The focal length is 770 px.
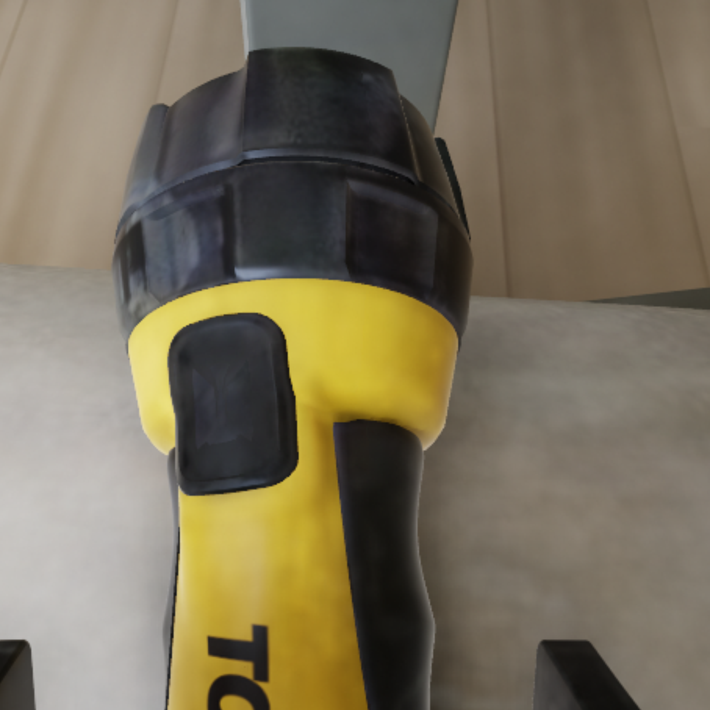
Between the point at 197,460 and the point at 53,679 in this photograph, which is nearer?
the point at 197,460

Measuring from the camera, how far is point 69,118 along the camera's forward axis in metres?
0.853

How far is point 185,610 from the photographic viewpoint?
0.366 feet

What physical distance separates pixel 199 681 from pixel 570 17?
39.87 inches

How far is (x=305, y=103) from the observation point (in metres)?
0.125

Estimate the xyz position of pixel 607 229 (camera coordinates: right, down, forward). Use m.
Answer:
(0.250, -0.123, 0.801)

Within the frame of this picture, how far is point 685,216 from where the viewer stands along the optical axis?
0.814 m

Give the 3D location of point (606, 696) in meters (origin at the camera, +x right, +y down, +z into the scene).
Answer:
(0.030, 0.041, 0.092)

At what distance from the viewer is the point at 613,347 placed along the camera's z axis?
206 millimetres

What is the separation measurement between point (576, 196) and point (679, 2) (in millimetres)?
353

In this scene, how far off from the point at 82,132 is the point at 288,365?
82.3 centimetres

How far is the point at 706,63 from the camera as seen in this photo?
3.075 ft

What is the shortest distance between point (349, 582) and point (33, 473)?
0.085 m

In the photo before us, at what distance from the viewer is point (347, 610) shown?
0.354ft

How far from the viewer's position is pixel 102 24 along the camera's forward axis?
0.938 metres

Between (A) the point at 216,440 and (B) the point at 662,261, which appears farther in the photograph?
(B) the point at 662,261

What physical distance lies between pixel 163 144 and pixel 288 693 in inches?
3.65

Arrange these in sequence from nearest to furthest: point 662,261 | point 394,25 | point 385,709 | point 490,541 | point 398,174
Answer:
1. point 385,709
2. point 398,174
3. point 490,541
4. point 394,25
5. point 662,261

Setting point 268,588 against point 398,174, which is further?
point 398,174

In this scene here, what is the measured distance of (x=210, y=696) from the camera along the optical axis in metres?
0.103

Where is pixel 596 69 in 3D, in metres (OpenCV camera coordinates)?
(0.272, -0.322, 0.925)

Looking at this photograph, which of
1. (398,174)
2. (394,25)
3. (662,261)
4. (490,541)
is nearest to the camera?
(398,174)

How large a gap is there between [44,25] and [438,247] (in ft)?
3.189
